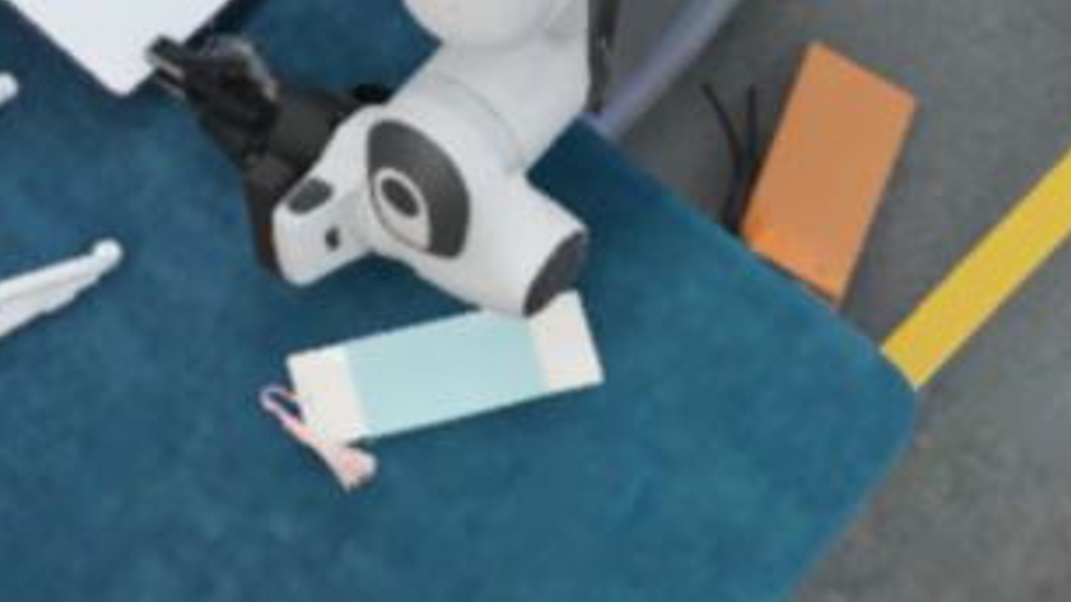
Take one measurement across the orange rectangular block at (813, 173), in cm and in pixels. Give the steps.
Real size ≈ 9.7 cm
Opposite edges: (766, 155), (880, 199)
Size in pixels = √((880 - 766)² + (199 - 155)²) = 122 px
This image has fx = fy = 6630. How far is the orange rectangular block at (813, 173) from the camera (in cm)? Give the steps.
Depth = focal length · real size / size in pixels = 6630 · 9.7 / 122 = 527.1 cm
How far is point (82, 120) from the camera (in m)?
4.571
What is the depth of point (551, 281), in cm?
432.6
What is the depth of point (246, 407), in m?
4.520
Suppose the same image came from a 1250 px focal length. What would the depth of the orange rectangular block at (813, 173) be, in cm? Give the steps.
Depth = focal length · real size / size in pixels = 1250 · 9.7 / 122 = 99.4 cm
